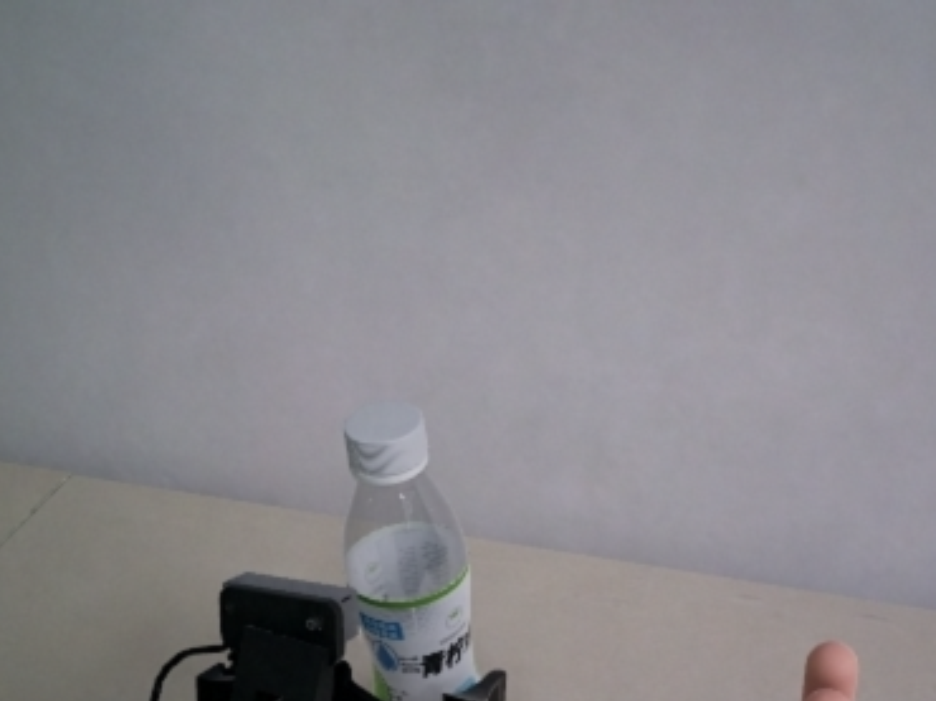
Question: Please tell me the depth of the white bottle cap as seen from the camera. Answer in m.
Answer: about 0.684m

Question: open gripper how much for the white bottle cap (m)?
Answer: about 0.041m

